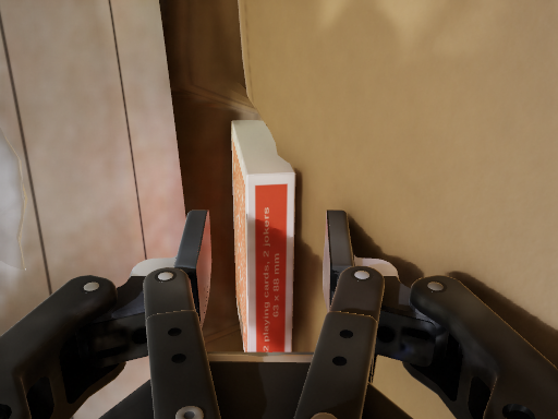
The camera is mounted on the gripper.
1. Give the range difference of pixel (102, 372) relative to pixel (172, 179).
-8.3 cm
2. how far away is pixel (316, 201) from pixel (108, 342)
8.8 cm
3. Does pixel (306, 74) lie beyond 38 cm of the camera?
no
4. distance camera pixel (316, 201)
21.4 cm
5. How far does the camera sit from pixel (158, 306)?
15.0 cm
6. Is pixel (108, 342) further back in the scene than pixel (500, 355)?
yes
